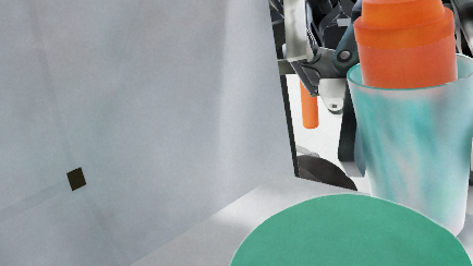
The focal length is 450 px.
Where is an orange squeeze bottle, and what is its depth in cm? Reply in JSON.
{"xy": [405, 53], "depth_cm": 13.6}
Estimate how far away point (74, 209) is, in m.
0.168
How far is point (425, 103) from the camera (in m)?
0.139
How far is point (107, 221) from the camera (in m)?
0.180
